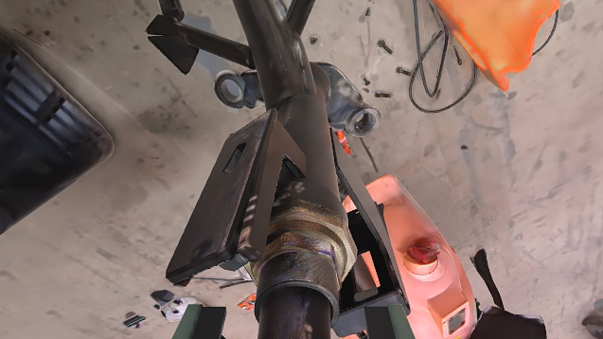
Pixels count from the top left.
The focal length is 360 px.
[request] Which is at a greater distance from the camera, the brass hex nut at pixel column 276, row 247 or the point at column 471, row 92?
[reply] The point at column 471, row 92 sits farther back.
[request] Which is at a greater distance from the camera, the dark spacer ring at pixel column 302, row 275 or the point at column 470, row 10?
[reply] The point at column 470, row 10 sits farther back.
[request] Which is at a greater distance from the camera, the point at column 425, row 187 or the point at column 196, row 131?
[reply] The point at column 425, row 187 sits farther back.
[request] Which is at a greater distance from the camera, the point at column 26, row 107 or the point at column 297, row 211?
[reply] The point at column 26, row 107 sits farther back.
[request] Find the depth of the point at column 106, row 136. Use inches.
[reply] 25.7 inches.
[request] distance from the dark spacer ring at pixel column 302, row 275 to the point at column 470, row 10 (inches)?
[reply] Roughly 27.9 inches.
